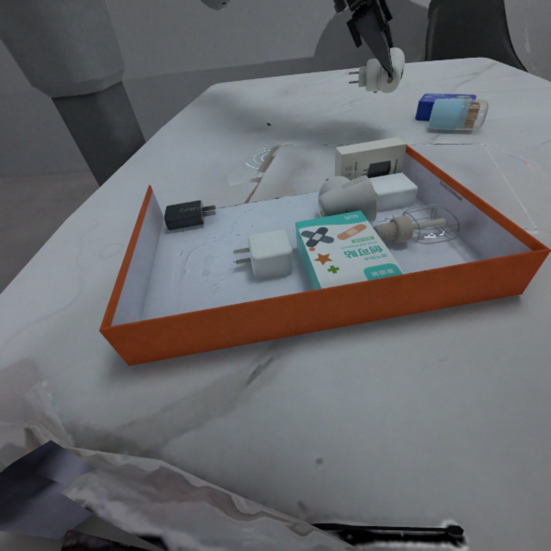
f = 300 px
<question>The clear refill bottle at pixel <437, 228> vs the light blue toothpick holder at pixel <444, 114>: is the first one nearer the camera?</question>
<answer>yes</answer>
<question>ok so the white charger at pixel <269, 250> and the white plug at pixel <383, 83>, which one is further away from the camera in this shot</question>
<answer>the white plug</answer>
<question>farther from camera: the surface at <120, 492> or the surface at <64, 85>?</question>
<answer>the surface at <64, 85></answer>
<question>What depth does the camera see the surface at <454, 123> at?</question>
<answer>~19.1 inches</answer>
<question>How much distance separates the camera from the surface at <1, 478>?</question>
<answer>~4.6 inches</answer>
